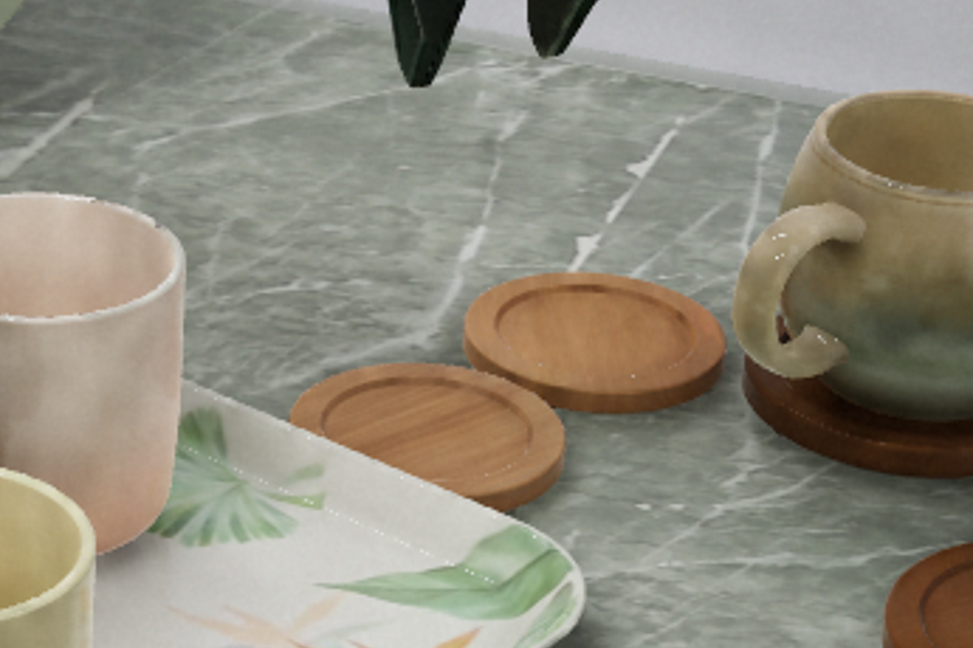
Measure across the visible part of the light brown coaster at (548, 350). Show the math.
Physical span ~ 9.0 cm
Opposite edges: (463, 332), (724, 353)
Span in pixels = sqrt((724 - 463)**2 + (353 - 332)**2) = 262 px
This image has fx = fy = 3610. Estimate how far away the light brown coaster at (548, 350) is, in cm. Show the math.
Depth = focal length * physical span / span in pixels = 3610 * 9.0 / 262 = 124.0 cm
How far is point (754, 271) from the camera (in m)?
1.149
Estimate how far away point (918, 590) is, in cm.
109.3
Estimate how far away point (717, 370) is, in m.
1.234
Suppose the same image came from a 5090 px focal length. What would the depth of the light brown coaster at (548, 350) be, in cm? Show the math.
Depth = focal length * physical span / span in pixels = 5090 * 9.0 / 262 = 174.8 cm
